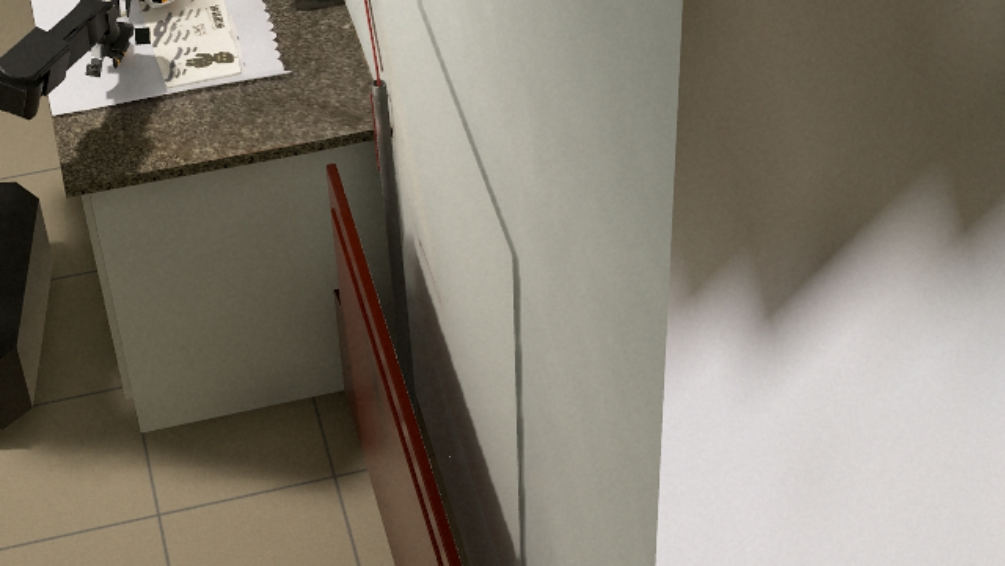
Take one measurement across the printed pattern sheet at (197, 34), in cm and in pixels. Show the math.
True size ≈ 17.4 cm
Opposite edges: (152, 46), (230, 27)
Size in pixels = √((230 - 152)² + (46 - 27)²) = 80 px
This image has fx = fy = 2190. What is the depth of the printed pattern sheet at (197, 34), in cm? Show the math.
Distance from the camera = focal length × true size / size in pixels = 2190 × 17.4 / 80 = 476.3 cm
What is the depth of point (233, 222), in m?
4.66
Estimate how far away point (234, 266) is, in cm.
474.9
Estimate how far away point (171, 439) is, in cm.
502.8
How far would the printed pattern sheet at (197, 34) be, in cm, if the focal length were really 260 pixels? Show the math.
Distance from the camera = focal length × true size / size in pixels = 260 × 17.4 / 80 = 56.5 cm
